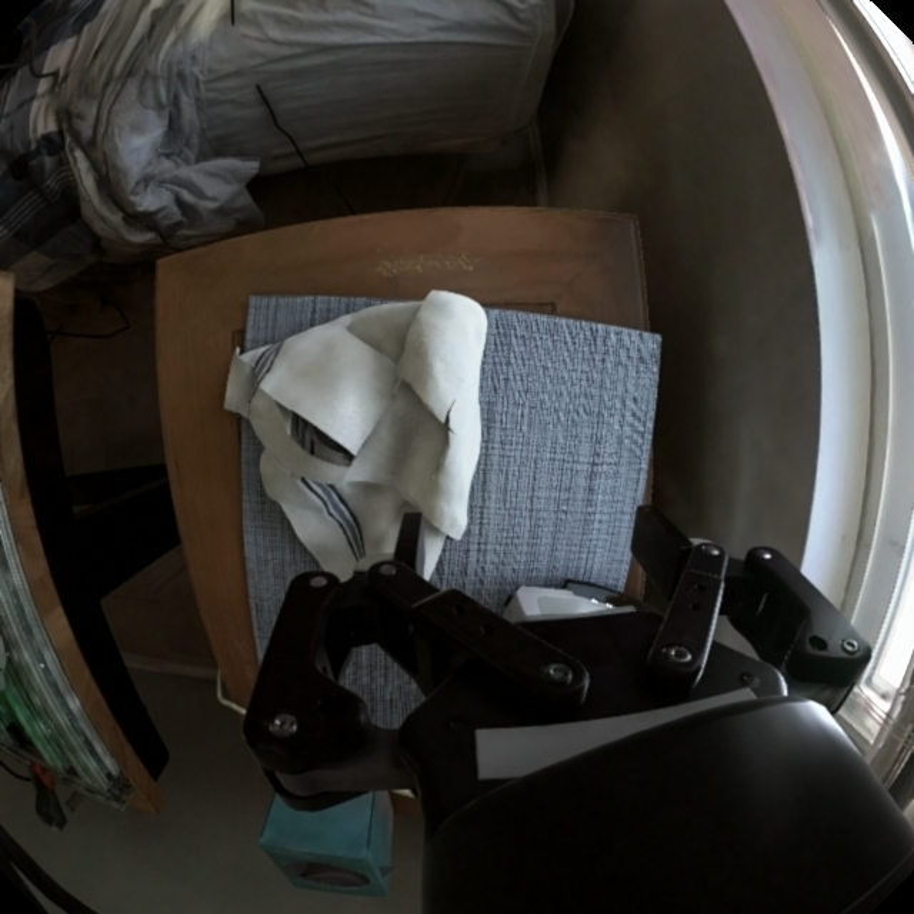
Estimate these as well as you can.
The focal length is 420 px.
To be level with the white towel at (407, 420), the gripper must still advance 9.7 cm.
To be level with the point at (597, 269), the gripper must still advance 17.3 cm.
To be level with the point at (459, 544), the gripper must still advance 14.0 cm.
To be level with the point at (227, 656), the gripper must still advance 11.8 cm.
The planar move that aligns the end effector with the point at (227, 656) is 25.4 cm left and 21.8 cm down.
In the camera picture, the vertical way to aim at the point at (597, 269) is up.
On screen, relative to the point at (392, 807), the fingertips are higher.
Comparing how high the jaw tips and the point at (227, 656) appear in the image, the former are higher.
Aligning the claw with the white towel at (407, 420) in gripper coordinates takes 5.8 cm left and 1.8 cm up.
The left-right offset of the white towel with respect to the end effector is 5.8 cm left.
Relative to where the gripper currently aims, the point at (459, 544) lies 2.5 cm left and 9.2 cm down.
